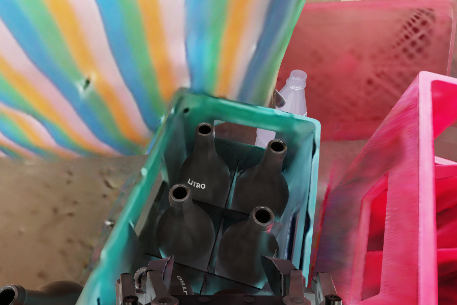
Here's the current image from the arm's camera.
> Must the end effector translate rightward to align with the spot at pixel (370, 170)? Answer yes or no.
Yes
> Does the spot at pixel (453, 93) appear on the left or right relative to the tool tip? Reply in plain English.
From the hand's current position, the spot at pixel (453, 93) is to the right.
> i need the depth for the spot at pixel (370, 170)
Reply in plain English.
The distance between the lens and the spot at pixel (370, 170) is 45.0 cm.
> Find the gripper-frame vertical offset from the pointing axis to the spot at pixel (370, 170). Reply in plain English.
In the gripper frame, the vertical correction needed to align with the spot at pixel (370, 170) is 6.2 cm up.
